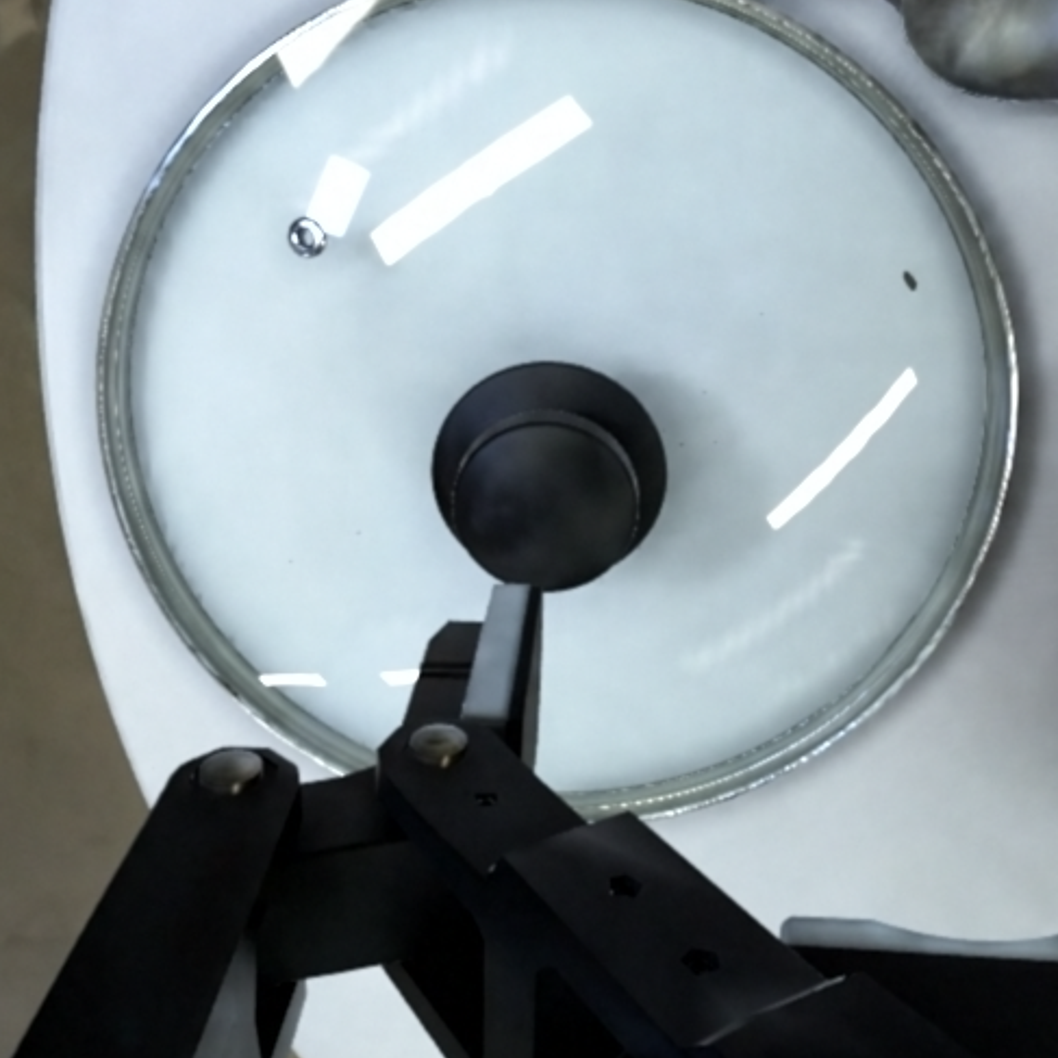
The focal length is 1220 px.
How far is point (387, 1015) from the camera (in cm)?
42.0
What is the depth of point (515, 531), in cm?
28.7
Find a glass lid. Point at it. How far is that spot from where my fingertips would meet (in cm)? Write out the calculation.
Where the fingertips would meet: at (821, 626), depth ≈ 16.9 cm
Glass lid: at (450, 250), depth ≈ 29.6 cm
Ahead = object depth − fingertip depth = 29.6 − 16.9 = 12.7 cm
Right of the fingertips ≈ -6.3 cm
Down from the fingertips ≈ -7.5 cm
Distance = √(ahead² + right² + down²) = √(12.7² + (-6.3)² + (-7.5)²) = 16.0 cm
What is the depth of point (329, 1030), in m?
0.423
